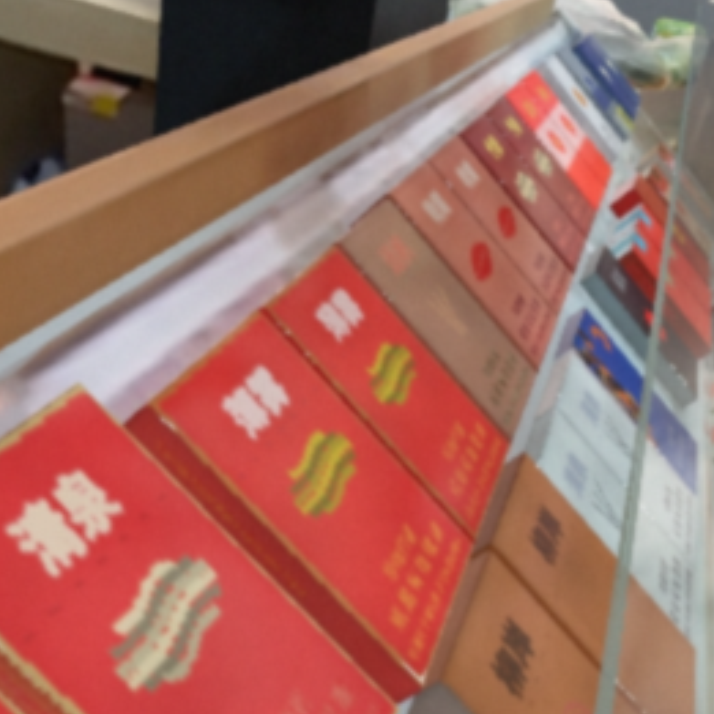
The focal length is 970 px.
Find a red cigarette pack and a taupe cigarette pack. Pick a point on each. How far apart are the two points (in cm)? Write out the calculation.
Red cigarette pack: pixel (545, 102), depth: about 59.0 cm
Taupe cigarette pack: pixel (392, 242), depth: about 31.1 cm
Gap across the image: about 16.1 cm
Depth gap = 59.0 - 31.1 = 27.9 cm
Total distance = sqrt(gap across the image^2 + depth gap^2) = sqrt(16.1^2 + 27.9^2) = 32.2 cm
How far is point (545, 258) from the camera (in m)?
0.42
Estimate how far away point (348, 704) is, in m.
0.19
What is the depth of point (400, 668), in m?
0.20
